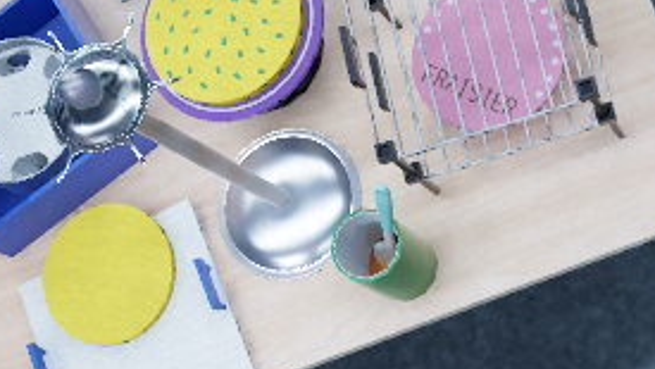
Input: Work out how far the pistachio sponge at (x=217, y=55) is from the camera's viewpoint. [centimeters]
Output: About 155 centimeters
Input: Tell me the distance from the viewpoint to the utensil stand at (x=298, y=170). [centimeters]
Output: About 159 centimeters
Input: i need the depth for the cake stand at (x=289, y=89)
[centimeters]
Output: About 153 centimeters
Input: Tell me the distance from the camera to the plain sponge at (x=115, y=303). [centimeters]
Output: About 162 centimeters
